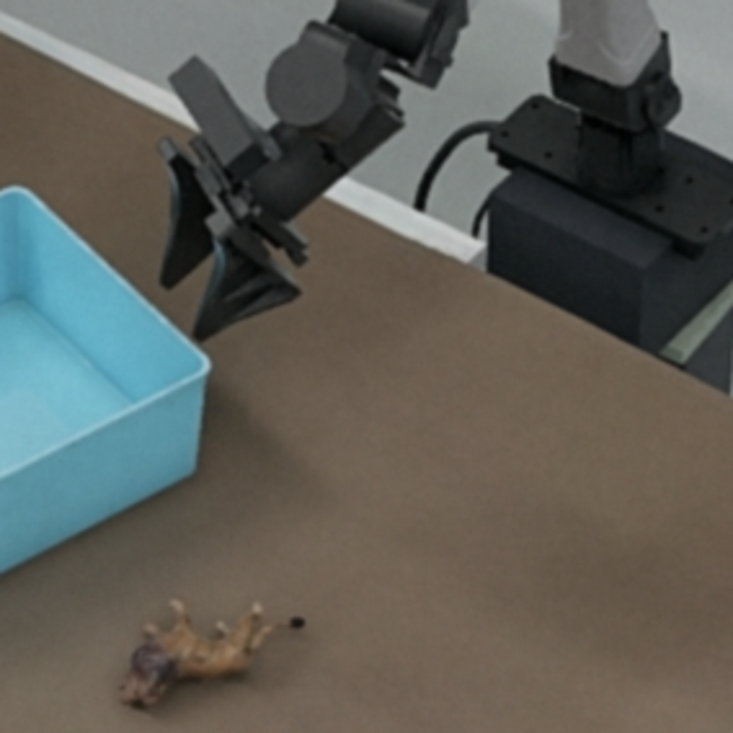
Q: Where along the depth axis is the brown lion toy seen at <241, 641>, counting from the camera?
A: 3.84 meters
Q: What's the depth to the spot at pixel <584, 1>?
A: 4.03 meters
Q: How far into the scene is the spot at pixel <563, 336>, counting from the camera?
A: 4.11 meters
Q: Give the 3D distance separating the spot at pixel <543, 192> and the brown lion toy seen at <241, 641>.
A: 0.54 meters
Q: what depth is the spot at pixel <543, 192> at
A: 4.23 meters
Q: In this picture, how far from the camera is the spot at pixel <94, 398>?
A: 4.05 meters
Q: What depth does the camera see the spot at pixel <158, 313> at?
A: 3.97 meters
